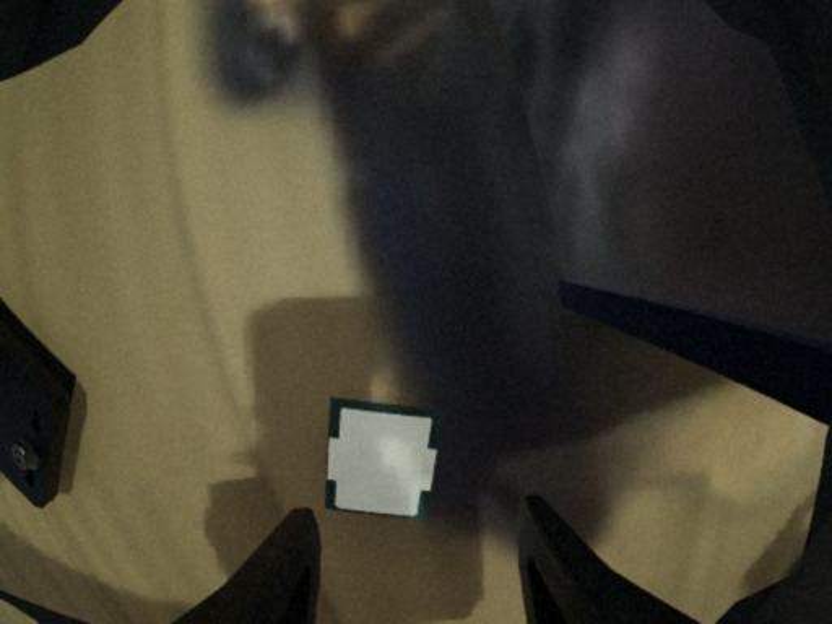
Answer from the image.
* **pixel 4,327 left-right relation to gripper:** Left.
* **sideways alignment to pixel 329,429:** Left by 2.8 centimetres.
* **pixel 590,57 lateral displacement from the fingertips:** Right by 3.7 centimetres.
* **Gripper-view vertical move to pixel 590,57:** Up.
* **pixel 4,327 ahead of fingertips along the tool axis:** 3.5 centimetres.
* **fingers to pixel 329,429 forward along the gripper's pointing direction:** 4.0 centimetres.
* **pixel 590,57 forward distance from tips along the approach axis:** 2.0 centimetres.
* **Tool tip up/down in camera frame to pixel 4,327:** Up.
